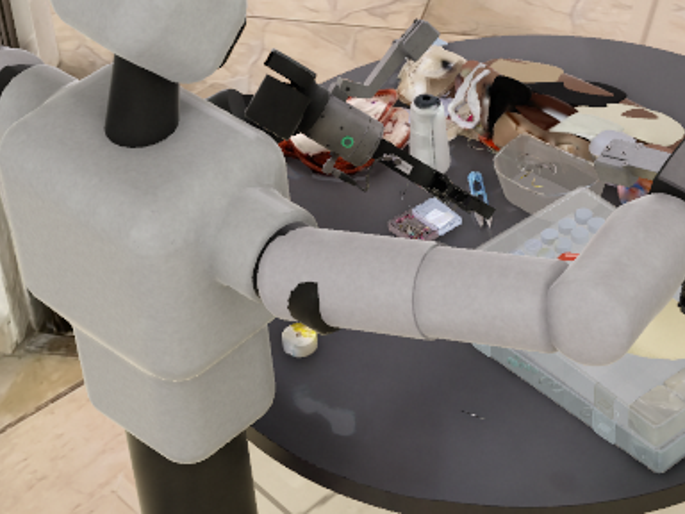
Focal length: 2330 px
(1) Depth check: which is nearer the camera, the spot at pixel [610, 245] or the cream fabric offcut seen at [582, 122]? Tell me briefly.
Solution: The spot at pixel [610, 245], by the look of it.
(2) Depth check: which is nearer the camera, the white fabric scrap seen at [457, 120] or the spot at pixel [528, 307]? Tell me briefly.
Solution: The spot at pixel [528, 307], by the look of it.
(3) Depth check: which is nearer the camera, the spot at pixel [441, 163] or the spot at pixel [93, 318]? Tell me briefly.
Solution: The spot at pixel [93, 318], by the look of it.
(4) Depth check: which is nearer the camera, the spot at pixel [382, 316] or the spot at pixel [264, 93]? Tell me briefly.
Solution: The spot at pixel [382, 316], by the look of it.
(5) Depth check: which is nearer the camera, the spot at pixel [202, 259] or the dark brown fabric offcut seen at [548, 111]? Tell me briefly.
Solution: The spot at pixel [202, 259], by the look of it.
